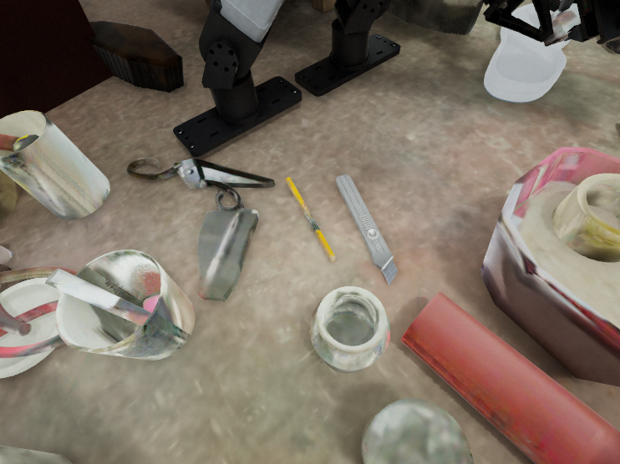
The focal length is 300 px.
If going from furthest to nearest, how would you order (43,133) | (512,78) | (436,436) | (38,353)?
1. (512,78)
2. (43,133)
3. (38,353)
4. (436,436)

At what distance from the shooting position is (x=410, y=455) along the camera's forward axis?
0.182 meters

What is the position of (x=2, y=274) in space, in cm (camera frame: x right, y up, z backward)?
(-34.9, -4.9, -34.0)

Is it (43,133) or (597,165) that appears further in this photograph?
(43,133)

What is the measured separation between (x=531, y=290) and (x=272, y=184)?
301 mm

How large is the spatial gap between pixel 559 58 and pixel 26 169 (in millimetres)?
749

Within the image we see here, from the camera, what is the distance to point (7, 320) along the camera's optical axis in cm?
30.0

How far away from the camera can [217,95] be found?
410 millimetres

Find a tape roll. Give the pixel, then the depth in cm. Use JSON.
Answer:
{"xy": [592, 241], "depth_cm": 23.9}

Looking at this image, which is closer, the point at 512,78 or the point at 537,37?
the point at 537,37

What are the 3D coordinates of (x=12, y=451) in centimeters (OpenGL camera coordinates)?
(-21.3, -15.7, -21.4)

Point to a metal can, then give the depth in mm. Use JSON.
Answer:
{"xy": [78, 185], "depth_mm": 375}

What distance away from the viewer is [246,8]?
314mm

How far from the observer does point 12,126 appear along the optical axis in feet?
1.174

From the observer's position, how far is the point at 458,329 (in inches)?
9.70

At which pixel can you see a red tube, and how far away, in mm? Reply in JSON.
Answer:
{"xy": [512, 377], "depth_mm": 226}

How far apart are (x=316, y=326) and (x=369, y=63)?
0.475 metres

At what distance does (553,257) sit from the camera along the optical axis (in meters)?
0.254

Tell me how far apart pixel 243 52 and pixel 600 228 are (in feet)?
1.253

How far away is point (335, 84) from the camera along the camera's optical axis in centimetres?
50.4
